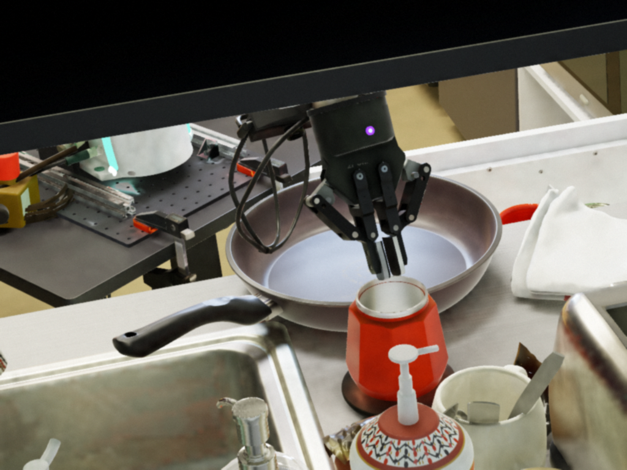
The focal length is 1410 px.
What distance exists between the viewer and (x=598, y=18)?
84.7 centimetres

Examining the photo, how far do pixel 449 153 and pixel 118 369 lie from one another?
2.230 feet

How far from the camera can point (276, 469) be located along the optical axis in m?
1.109

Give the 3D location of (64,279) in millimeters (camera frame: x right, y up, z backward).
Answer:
(-339, -61, -1912)

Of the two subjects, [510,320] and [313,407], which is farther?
[510,320]

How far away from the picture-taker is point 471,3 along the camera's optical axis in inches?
32.51

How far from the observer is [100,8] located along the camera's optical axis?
783 mm

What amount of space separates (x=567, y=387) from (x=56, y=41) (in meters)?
0.612

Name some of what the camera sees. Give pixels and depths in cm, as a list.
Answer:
- metal utensil (536, 392): 114.3 cm

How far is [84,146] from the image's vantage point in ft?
6.997

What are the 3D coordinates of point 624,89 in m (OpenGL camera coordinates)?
(0.590, 0.276, -2.665)

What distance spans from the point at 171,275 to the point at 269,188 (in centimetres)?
21.0

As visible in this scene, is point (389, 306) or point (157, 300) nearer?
point (389, 306)

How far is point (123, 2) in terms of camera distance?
2.572 ft

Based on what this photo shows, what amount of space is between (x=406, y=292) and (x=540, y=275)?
196mm

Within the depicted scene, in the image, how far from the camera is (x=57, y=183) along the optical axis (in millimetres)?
2139

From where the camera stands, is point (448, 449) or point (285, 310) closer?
point (448, 449)

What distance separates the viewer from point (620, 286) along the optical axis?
1.219 meters
